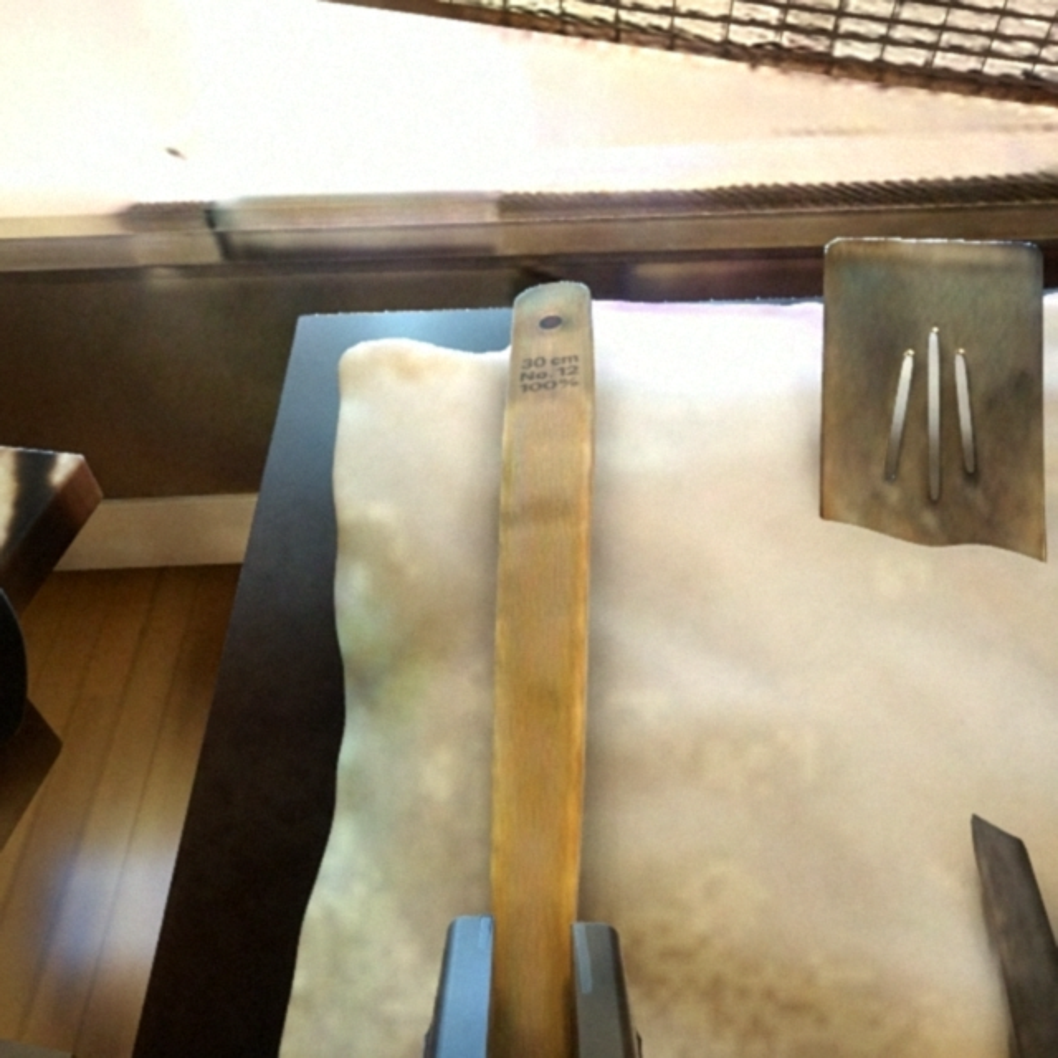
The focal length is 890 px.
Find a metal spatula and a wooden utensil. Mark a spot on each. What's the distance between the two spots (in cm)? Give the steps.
Metal spatula: at (986, 283), depth ≈ 22.2 cm
Wooden utensil: at (534, 448), depth ≈ 20.8 cm
Gap across the image ≈ 12.0 cm
Depth gap = 22.2 - 20.8 = 1.4 cm
Distance = √(gap across the image² + depth gap²) = √(12.0² + 1.4²) = 12.1 cm
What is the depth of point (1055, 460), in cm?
22.8
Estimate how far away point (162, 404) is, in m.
1.06
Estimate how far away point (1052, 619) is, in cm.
19.8
